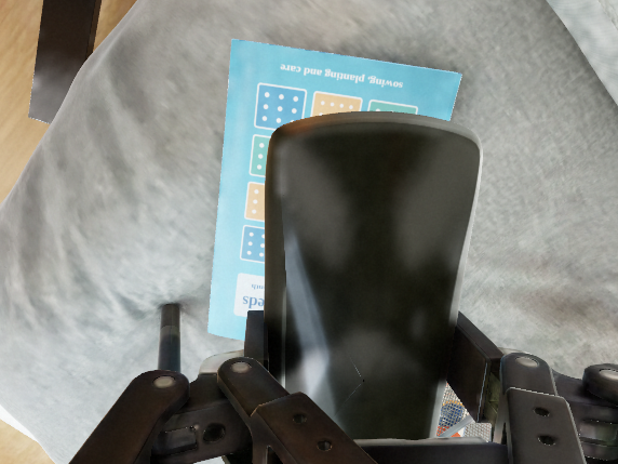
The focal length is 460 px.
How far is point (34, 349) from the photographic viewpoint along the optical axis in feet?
1.485

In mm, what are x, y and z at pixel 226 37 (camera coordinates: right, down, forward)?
(-70, -162, 389)

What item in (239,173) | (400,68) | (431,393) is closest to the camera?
(431,393)

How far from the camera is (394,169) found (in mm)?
124

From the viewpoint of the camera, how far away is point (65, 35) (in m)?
0.678

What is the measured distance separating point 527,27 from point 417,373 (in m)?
0.310

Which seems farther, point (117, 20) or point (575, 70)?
point (117, 20)

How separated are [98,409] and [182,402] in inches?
17.70

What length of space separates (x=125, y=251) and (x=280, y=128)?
32.8cm

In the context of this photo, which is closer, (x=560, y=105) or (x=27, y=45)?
(x=560, y=105)

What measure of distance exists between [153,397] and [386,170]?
0.264 feet

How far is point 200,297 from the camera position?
17.30 inches

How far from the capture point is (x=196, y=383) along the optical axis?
0.379 feet

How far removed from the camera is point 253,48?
311 millimetres

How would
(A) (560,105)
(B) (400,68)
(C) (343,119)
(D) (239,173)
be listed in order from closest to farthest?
(C) (343,119)
(B) (400,68)
(D) (239,173)
(A) (560,105)

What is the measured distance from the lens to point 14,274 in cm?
46.2

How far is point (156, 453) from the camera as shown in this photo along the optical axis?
104 mm

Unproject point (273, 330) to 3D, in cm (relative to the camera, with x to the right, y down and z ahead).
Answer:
(-1.1, 3.1, 14.3)

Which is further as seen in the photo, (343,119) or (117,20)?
(117,20)

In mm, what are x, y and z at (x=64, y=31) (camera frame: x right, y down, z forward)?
(-363, -295, 677)

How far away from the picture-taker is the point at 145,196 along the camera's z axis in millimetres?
399

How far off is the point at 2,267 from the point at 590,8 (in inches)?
21.77

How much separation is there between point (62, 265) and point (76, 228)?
4.4cm
